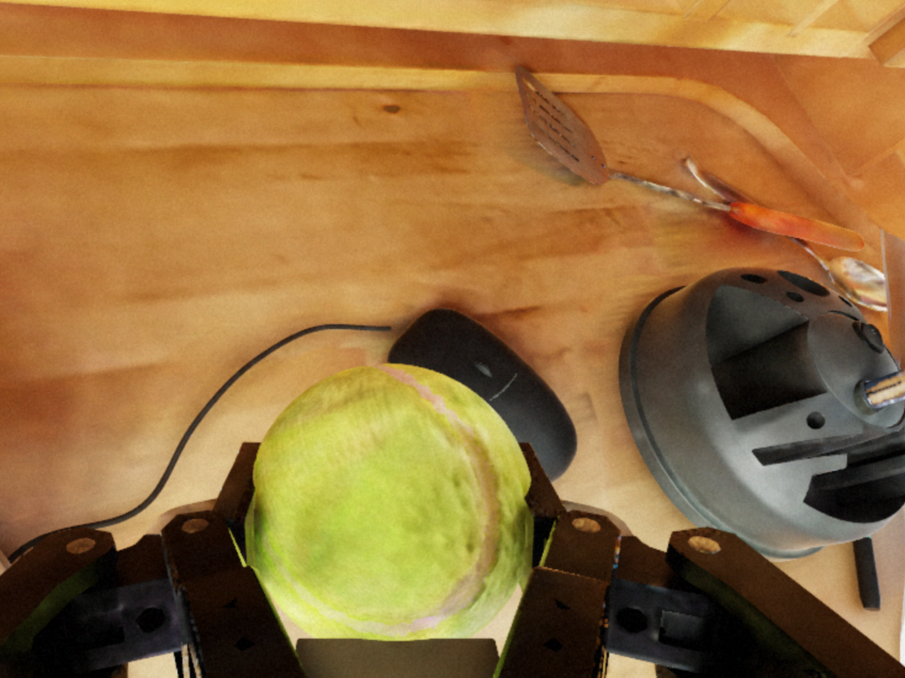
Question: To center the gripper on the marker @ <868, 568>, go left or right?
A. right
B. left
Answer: A

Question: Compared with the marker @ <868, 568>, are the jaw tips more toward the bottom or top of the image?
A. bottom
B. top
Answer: B

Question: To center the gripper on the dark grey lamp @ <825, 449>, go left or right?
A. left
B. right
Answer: B

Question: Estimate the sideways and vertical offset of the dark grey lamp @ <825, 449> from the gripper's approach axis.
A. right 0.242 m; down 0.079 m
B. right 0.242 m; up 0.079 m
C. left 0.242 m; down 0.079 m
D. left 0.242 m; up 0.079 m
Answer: A

